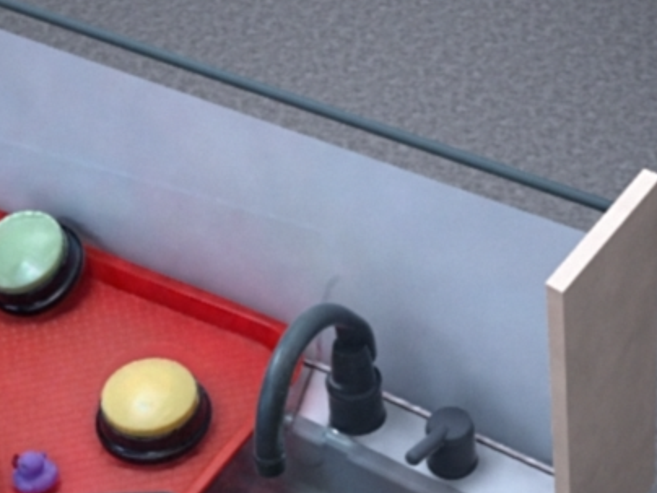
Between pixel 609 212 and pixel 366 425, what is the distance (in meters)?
0.341

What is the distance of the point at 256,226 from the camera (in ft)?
4.814

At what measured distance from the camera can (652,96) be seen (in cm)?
289.2

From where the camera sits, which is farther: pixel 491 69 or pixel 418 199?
pixel 491 69

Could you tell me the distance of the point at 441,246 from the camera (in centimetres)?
135.7

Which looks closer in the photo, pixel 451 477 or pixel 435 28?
pixel 451 477

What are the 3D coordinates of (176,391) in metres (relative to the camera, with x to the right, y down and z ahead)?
(-0.112, 0.107, 1.450)

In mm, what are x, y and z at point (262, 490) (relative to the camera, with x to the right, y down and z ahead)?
(-51, 187, 1508)

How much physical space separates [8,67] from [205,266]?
0.714ft

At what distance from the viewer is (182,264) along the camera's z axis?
155.5cm

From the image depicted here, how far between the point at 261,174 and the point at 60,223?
24.1 centimetres

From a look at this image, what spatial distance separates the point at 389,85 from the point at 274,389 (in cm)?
168.1

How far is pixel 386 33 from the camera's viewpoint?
307.0 cm

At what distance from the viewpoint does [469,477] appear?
55.94 inches

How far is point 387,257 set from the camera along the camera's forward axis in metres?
1.400

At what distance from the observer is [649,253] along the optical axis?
1234 mm

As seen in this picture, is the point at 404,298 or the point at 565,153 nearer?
the point at 404,298
